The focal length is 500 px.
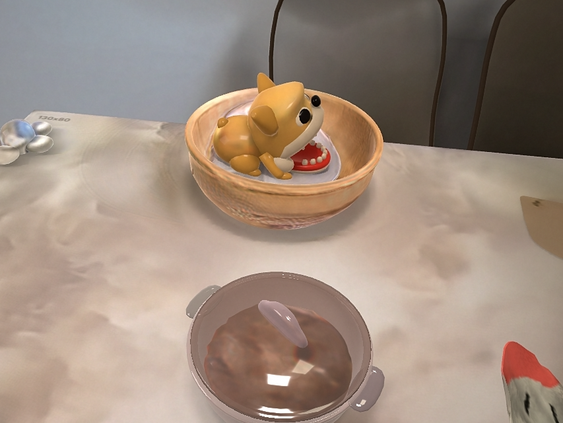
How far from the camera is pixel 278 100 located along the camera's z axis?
0.612 m

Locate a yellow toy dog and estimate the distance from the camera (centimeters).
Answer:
(244, 137), 63.7 centimeters

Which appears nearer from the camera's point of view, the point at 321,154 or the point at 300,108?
the point at 300,108

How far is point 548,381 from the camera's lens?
31.1 cm

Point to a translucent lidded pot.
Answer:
[262, 351]

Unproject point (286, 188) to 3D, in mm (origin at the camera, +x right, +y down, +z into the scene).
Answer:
(5, -26, 550)

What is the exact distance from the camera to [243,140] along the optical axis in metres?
0.637

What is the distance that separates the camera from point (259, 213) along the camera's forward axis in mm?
582

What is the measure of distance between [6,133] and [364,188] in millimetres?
518

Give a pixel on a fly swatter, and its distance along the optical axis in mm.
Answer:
(556, 222), 684 mm

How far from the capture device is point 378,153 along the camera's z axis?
0.615m

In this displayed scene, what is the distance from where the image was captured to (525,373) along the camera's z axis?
30.6 cm

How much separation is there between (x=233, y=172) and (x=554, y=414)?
0.442 metres

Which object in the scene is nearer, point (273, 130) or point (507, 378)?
point (507, 378)

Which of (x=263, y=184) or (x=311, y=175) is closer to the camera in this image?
(x=263, y=184)

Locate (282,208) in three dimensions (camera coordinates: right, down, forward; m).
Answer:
(0.001, -0.004, 0.572)

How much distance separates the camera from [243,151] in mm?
639

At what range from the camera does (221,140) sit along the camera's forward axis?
643 millimetres

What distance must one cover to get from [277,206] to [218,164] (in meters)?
0.123
